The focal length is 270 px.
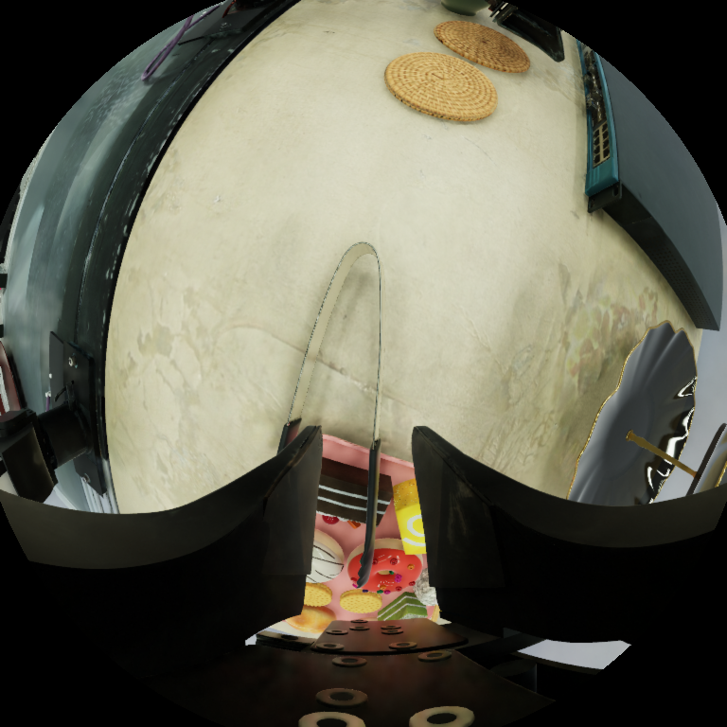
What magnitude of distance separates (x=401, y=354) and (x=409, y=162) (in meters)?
0.14

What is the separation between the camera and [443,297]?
0.17 m

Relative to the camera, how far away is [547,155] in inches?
5.61

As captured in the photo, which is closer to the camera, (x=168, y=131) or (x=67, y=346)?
(x=168, y=131)

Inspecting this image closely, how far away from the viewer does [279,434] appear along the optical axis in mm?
189

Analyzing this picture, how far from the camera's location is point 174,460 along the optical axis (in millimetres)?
198

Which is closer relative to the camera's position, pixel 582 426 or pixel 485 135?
pixel 485 135

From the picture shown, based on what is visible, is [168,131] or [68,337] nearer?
[168,131]

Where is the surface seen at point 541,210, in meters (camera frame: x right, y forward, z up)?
(0.140, 0.153, 0.120)

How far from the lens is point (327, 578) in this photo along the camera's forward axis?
180mm

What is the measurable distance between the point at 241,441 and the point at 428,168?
25.0 cm

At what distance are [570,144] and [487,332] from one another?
0.721ft

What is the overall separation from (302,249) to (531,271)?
0.17 m

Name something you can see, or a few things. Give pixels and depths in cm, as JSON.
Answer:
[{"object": "yellow round biscuit", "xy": [363, 601], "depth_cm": 20.8}, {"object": "brown woven coaster", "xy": [429, 75], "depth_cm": 12.5}]

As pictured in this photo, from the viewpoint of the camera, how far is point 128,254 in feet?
0.54

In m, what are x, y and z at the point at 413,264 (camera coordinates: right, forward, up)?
(0.033, 0.166, 0.065)

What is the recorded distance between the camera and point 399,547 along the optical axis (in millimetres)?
185

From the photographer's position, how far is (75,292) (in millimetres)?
167
